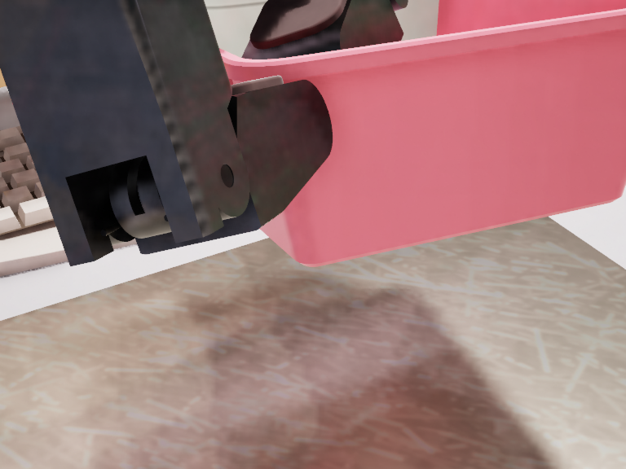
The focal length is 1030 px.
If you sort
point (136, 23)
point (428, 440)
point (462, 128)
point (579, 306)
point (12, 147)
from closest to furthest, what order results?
1. point (136, 23)
2. point (462, 128)
3. point (428, 440)
4. point (579, 306)
5. point (12, 147)

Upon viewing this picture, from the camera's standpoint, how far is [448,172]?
1.019 ft

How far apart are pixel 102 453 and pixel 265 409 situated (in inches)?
2.77

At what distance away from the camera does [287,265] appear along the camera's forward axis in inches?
21.21

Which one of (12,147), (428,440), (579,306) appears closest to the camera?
(428,440)

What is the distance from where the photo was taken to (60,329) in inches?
19.74

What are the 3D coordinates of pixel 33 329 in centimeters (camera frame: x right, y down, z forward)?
(-13.6, 4.6, 50.3)

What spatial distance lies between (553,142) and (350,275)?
0.721 ft

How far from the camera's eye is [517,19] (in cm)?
40.7

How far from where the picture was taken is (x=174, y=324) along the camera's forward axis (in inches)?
19.67

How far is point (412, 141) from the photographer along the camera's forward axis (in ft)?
0.984

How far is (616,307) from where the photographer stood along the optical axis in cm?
49.1

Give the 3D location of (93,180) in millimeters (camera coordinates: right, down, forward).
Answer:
(-47, -12, 218)

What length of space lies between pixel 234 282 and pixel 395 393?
12.0 centimetres

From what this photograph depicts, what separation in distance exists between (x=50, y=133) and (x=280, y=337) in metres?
0.288

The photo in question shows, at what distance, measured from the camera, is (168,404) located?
449mm

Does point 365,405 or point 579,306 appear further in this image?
point 579,306

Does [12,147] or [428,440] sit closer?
[428,440]

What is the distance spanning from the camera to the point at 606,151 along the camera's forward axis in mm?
331

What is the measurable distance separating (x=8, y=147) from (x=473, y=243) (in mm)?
292

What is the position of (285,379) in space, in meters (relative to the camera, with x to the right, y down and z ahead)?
(-0.012, 0.065, 0.460)

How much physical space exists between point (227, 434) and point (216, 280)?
117 millimetres

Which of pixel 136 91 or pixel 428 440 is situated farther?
pixel 428 440
